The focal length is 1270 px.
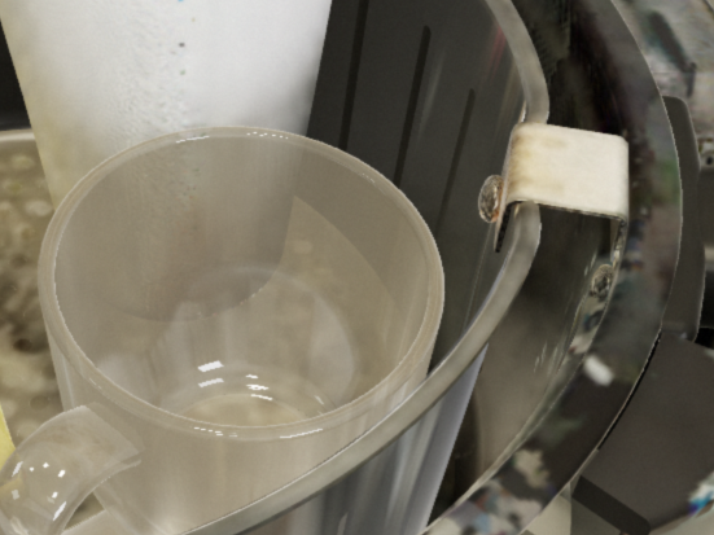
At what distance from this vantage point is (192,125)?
0.263 m

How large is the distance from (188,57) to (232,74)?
12 mm

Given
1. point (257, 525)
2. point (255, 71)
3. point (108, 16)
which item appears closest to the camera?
point (257, 525)

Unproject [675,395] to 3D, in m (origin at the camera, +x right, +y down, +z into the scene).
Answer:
(0.050, 0.020, 0.201)

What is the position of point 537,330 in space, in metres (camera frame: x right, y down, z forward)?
(0.039, 0.014, 0.277)

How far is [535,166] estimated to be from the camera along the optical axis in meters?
0.225

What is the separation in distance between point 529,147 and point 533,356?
63mm

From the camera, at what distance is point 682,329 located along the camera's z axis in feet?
0.687

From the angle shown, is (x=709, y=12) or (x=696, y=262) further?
(x=709, y=12)

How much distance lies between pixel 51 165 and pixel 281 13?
7.4cm

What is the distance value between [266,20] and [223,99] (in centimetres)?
2.0

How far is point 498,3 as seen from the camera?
0.844 ft

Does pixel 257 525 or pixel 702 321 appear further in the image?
pixel 702 321

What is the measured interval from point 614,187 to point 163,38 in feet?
0.290

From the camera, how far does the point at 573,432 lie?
7.61 inches

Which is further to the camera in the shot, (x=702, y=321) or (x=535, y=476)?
(x=702, y=321)

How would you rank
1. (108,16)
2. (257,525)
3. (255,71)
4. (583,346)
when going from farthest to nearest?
(255,71)
(108,16)
(583,346)
(257,525)

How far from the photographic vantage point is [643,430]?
0.196 metres

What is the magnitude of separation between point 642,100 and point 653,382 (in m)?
0.066

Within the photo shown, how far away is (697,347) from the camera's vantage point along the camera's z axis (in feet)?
0.682

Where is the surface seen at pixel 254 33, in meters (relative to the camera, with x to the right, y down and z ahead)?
(-0.020, -0.046, 0.249)

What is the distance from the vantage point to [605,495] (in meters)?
0.189

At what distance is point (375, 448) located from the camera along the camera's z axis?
184mm
